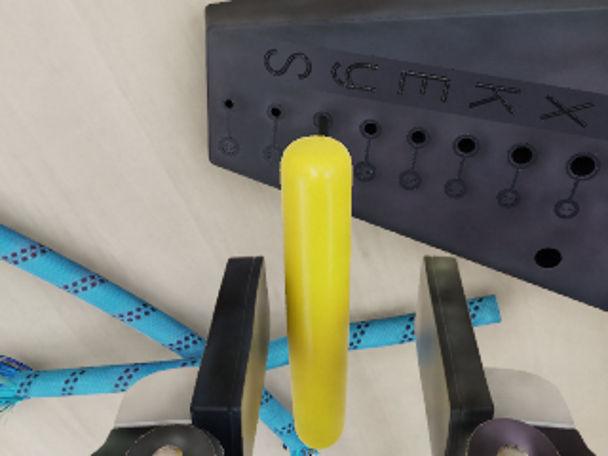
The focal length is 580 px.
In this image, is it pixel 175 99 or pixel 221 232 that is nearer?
pixel 175 99

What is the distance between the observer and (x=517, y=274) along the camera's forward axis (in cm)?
20.9

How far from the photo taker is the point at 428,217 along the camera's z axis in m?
0.20

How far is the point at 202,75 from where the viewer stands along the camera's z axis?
20.7 cm

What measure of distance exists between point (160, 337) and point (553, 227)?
176 mm

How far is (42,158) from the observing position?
232 millimetres

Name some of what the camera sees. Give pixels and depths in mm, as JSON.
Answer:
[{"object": "small yellow hex key", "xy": [306, 190], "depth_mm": 94}, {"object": "blue rope", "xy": [94, 380], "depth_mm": 275}]

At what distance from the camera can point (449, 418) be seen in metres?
0.09

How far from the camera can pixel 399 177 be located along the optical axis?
0.646ft

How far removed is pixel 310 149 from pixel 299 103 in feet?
0.32

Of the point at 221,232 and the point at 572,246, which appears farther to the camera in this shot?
the point at 221,232

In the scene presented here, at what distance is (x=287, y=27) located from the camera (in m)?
0.18

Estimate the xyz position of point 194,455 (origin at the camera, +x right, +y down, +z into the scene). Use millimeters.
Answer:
(-14, 29, 77)

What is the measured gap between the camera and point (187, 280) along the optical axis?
10.49 inches

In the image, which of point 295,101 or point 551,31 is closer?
point 551,31

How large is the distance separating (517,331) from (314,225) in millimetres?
212

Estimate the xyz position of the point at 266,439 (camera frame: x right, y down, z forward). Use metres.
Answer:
(-0.020, 0.119, 0.336)

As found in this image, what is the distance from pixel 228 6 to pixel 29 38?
7.2 centimetres
